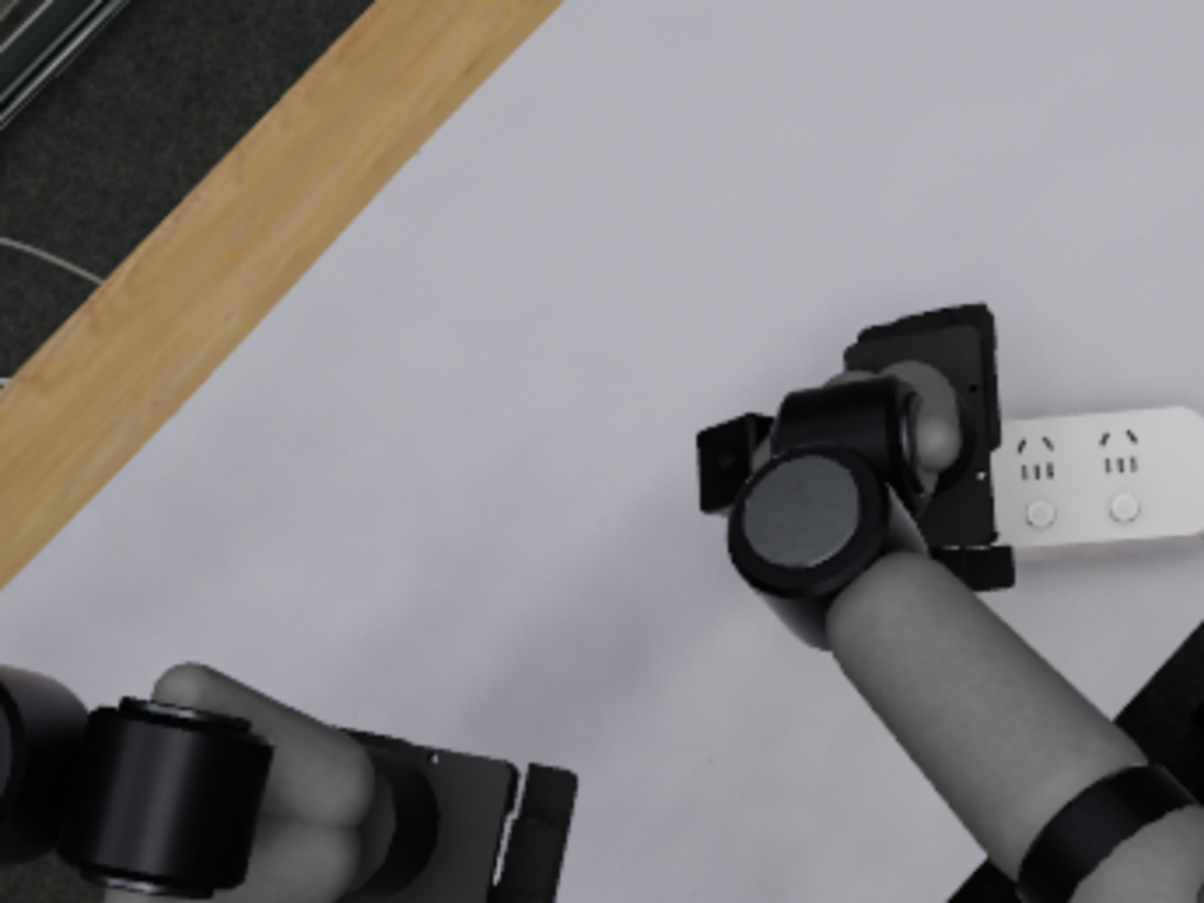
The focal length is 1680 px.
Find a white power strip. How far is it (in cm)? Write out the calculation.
Location: (1090, 491)
Endpoints: (1114, 413), (1125, 552)
Apparent size = √((1125 − 1114)² + (552 − 413)²) = 139 px
True size ≈ 7.1 cm
Depth = focal length × true size / apparent size = 1680 × 7.1 / 139 = 85.8 cm
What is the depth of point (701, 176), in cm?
93.7
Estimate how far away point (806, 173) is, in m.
0.930
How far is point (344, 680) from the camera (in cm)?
91.5
